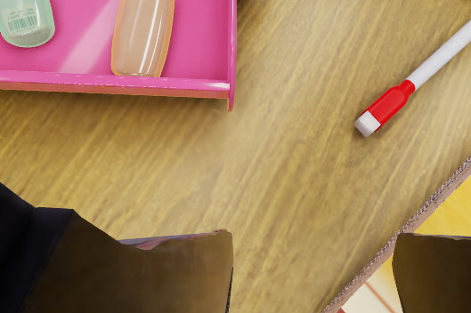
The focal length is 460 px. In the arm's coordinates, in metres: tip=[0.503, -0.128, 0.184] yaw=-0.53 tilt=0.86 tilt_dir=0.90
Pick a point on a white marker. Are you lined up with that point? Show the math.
White marker: at (422, 73)
Where the gripper would land if lowered vertically: (258, 250)
Gap right in the image ≈ 0.093 m
Gap up in the image ≈ 0.101 m
Image right, in the arm's axes = (cos(yaw), sin(yaw)) = (cos(-0.53), sin(-0.53)) = (0.863, -0.506)
Image up, in the arm's axes = (-sin(yaw), cos(yaw)) = (0.506, 0.863)
Move = gap right × image right + gap up × image up = 0.093 × (0.863, -0.506) + 0.101 × (0.506, 0.863) = (0.131, 0.040) m
New position = tip + move = (0.503, -0.128) + (0.131, 0.040) = (0.634, -0.088) m
Length of the move = √(0.131² + 0.040²) = 0.137 m
Lined up (within 0.02 m)? 0.137 ≥ 0.02, so no
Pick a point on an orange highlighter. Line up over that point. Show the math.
Orange highlighter: at (145, 28)
Where the gripper would land if lowered vertically: (258, 250)
Gap right in the image ≈ -0.059 m
Gap up in the image ≈ 0.105 m
Image right, in the arm's axes = (cos(yaw), sin(yaw)) = (cos(-0.53), sin(-0.53)) = (0.863, -0.506)
Image up, in the arm's axes = (-sin(yaw), cos(yaw)) = (0.506, 0.863)
Move = gap right × image right + gap up × image up = -0.059 × (0.863, -0.506) + 0.105 × (0.506, 0.863) = (0.002, 0.120) m
New position = tip + move = (0.503, -0.128) + (0.002, 0.120) = (0.505, -0.008) m
Length of the move = √(0.002² + 0.120²) = 0.120 m
Lined up before moving (within 0.02 m)? 0.120 ≥ 0.02, so no
